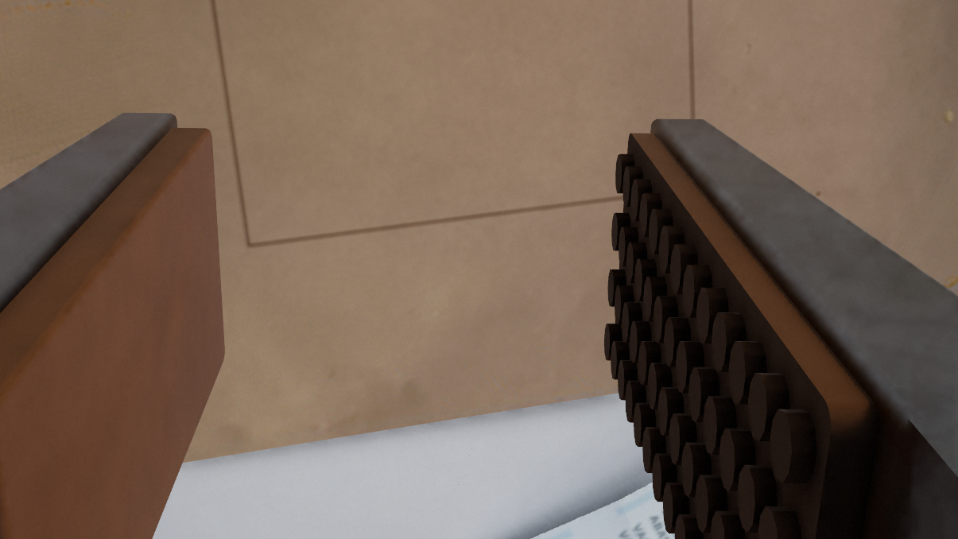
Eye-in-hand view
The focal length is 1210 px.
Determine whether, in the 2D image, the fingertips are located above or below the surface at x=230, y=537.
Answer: Above.
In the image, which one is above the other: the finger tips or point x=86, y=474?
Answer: The finger tips.
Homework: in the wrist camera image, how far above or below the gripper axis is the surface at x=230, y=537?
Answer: Down by 13.8 cm.
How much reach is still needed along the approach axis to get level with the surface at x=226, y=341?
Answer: 18.8 cm.
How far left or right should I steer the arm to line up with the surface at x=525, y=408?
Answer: Right by 2.7 cm.
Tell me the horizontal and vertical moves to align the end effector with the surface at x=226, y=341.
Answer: Left by 5.0 cm; down by 8.4 cm.
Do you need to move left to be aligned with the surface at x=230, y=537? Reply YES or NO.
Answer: YES.
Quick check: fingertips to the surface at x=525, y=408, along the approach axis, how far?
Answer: 20.4 cm.
